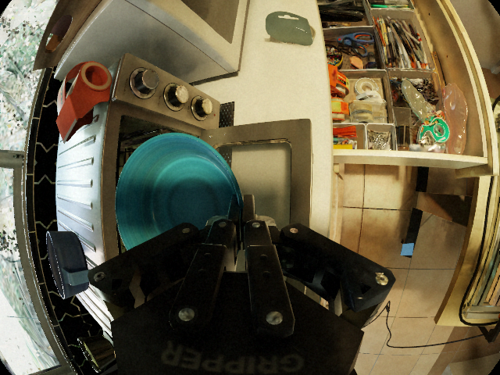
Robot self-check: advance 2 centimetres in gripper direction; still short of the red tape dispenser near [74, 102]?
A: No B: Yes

B

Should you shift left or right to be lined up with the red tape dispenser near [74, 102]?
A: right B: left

B

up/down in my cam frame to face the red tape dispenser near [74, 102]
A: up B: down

A

